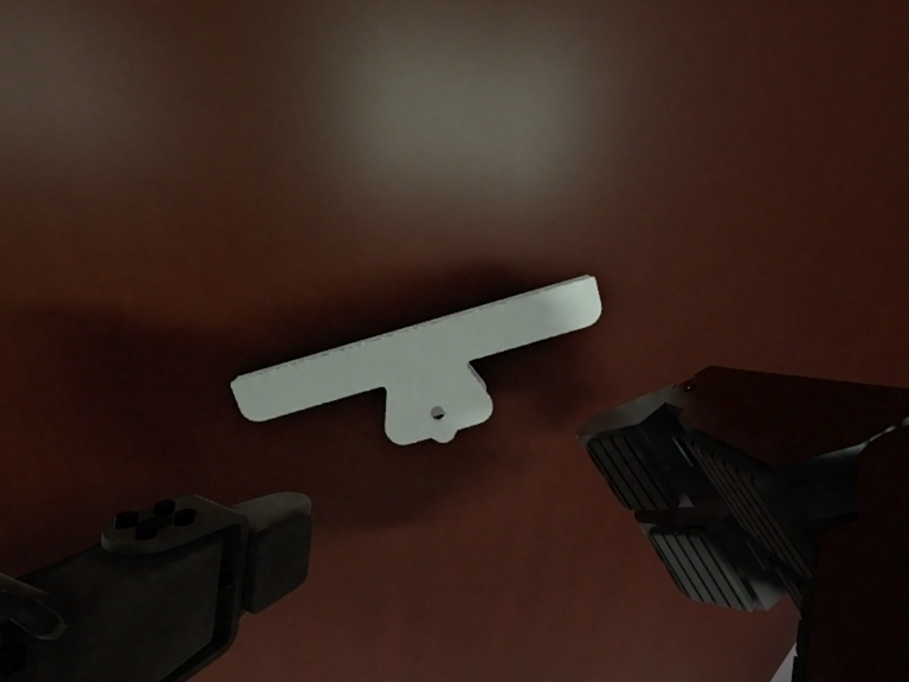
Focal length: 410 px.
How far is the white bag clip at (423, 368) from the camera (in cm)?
16.8
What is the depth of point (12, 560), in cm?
19.1
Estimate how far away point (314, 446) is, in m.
0.185
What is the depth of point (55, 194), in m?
0.133
